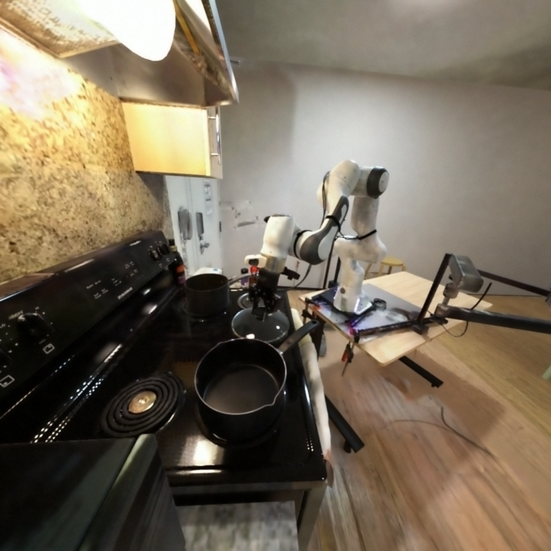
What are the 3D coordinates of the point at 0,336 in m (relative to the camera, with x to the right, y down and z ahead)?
(-0.465, 0.102, 0.336)

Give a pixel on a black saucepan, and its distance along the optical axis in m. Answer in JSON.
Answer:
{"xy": [234, 410], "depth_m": 0.458}

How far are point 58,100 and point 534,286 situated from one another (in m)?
1.520

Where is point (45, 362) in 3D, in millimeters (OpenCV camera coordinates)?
(-448, 169, 386)

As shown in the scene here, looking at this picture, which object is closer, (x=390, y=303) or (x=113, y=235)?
(x=113, y=235)

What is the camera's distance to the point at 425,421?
136.3 centimetres

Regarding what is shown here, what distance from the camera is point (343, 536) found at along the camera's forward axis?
0.884 m

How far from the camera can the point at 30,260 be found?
1.496ft

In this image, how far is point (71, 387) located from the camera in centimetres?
47.5

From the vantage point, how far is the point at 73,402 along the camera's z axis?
1.526ft

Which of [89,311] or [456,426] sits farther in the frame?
[456,426]

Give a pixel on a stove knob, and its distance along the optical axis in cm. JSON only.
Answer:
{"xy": [42, 324], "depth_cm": 37.3}

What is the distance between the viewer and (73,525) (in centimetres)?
16.0

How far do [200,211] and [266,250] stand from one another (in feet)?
4.351

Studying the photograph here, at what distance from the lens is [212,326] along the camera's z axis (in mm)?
753

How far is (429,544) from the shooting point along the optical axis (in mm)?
876

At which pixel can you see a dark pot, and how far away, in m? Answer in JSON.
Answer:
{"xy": [205, 288], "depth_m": 0.923}

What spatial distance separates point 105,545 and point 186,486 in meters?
0.251

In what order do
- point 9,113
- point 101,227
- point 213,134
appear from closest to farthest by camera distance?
point 9,113 < point 101,227 < point 213,134

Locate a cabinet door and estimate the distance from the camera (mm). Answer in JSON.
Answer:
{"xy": [211, 147], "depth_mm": 824}

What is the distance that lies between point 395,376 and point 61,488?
6.706 feet
